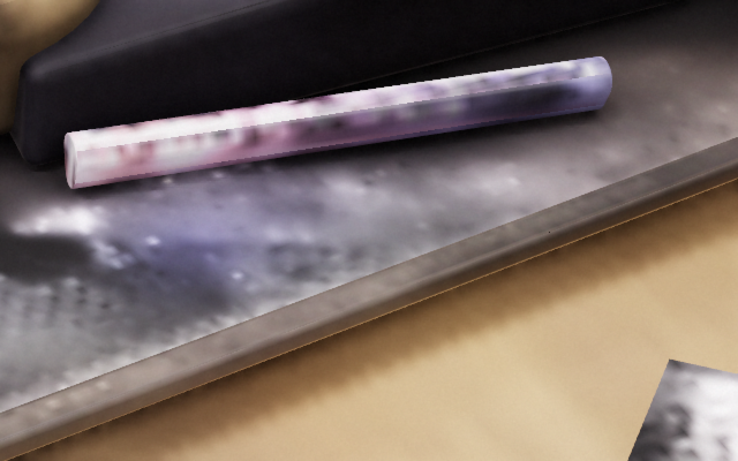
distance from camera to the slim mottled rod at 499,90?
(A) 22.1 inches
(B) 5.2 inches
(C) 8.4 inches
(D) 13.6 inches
A
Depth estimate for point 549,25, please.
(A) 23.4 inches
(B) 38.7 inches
A
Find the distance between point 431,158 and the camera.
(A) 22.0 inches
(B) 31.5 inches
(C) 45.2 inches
A
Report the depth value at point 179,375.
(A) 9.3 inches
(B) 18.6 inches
B
